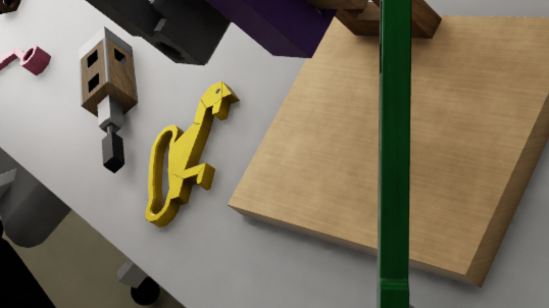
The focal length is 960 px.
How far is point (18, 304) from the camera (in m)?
1.246
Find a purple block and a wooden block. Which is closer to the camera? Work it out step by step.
Purple block: pixel (259, 2), depth ≈ 33.3 cm
Wooden block: pixel (112, 62), depth ≈ 67.8 cm
Compare the depths: 33.3 < 67.8
Closer: purple block
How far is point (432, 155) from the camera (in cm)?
42.8
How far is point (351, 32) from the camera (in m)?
0.515
